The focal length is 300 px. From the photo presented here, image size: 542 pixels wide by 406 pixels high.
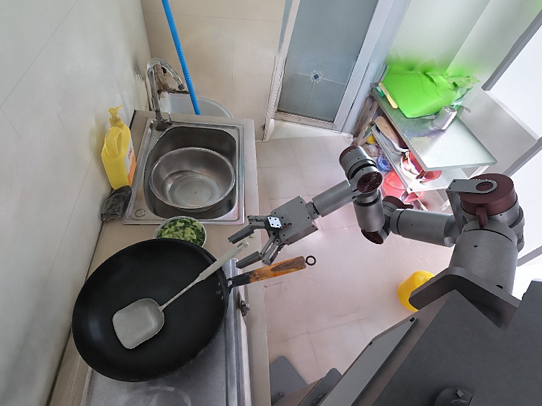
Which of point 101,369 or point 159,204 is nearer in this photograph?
point 101,369

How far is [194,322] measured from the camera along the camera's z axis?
29.93 inches

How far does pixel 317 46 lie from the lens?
81.03 inches

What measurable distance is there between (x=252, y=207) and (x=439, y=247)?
1.518 metres

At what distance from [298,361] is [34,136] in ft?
4.482

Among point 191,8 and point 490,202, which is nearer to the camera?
point 490,202

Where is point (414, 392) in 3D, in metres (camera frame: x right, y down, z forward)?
(0.153, 0.201, 0.303)

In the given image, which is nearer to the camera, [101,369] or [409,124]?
[101,369]

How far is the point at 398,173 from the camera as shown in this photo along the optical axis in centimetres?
190.9

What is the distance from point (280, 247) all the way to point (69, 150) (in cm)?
61.6

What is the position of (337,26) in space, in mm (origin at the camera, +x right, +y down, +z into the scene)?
(447, -1169, 1943)

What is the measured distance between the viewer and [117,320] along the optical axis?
0.736 meters

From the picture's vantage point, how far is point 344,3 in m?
1.837

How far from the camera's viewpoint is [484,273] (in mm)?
459

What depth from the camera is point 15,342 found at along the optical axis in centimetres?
63.7

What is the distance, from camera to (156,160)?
1.338 metres

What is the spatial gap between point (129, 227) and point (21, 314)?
42.2 centimetres

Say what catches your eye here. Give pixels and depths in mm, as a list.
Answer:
- round steel basin [202,181]: 1417 mm
- metal spatula [127,319]: 742 mm
- yellow jug [123,167]: 1043 mm
